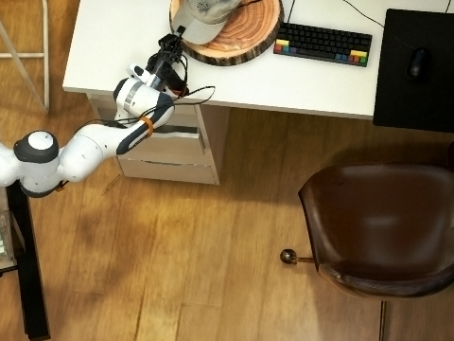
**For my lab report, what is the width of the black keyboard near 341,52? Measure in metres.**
0.10 m

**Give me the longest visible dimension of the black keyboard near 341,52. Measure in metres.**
0.29 m

